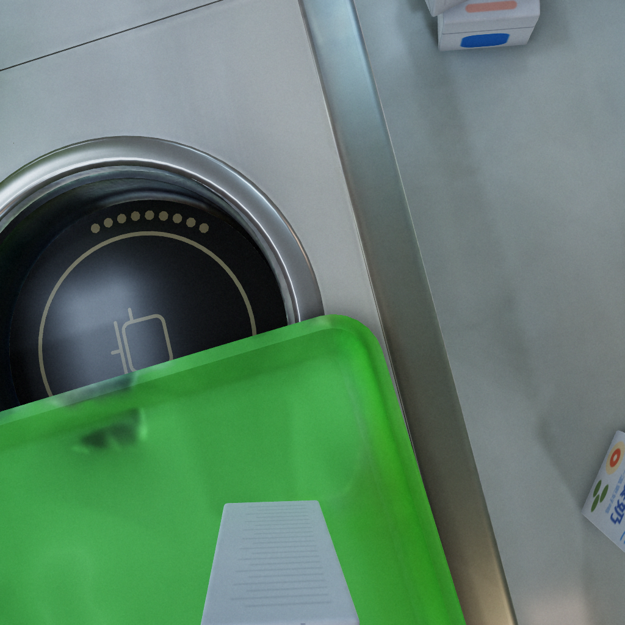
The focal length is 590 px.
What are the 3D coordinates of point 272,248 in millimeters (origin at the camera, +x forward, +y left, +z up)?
(322, 22, 35)

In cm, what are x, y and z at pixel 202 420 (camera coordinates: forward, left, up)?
(32.1, 6.0, -5.8)

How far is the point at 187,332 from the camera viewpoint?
0.370 metres

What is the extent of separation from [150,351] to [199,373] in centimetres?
7.4

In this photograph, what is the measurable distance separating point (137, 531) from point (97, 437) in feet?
0.182

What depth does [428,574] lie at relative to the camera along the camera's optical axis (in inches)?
11.48

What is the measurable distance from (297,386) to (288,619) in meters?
0.171

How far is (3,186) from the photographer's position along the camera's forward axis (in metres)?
0.343

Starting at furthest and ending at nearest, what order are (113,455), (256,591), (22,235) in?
1. (22,235)
2. (113,455)
3. (256,591)

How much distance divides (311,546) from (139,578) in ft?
0.551

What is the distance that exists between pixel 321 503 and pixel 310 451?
0.090 ft

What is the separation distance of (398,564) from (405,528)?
21mm

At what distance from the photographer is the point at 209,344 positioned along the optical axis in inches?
14.46

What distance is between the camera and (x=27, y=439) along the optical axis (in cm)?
33.0

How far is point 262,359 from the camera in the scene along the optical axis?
1.016 ft

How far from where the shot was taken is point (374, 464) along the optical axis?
307 millimetres

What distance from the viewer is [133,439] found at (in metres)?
0.325

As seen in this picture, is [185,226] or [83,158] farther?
[185,226]

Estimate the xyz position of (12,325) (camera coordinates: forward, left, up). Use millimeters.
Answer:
(384, 195, -9)

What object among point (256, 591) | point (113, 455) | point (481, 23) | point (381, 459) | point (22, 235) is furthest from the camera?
point (481, 23)

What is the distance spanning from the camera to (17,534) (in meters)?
0.331

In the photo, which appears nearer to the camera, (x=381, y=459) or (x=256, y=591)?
(x=256, y=591)

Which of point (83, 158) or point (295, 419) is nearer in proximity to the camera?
point (295, 419)
